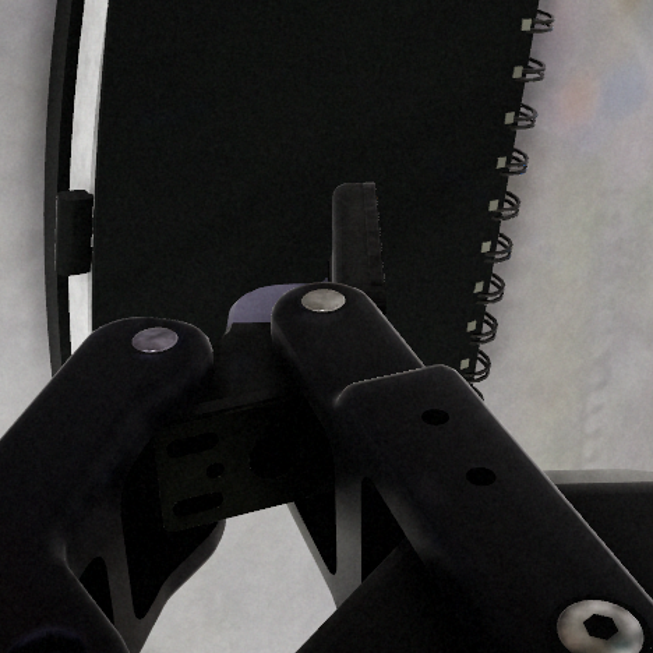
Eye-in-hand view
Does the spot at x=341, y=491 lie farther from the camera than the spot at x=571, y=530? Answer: Yes
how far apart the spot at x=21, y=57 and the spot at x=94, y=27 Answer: Around 2.1 cm
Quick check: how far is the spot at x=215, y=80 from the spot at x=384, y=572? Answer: Around 18.7 cm
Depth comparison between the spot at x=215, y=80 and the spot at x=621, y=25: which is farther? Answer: The spot at x=621, y=25
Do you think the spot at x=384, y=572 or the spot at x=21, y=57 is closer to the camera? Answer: The spot at x=384, y=572
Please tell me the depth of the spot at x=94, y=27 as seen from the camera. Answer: Around 24.7 cm
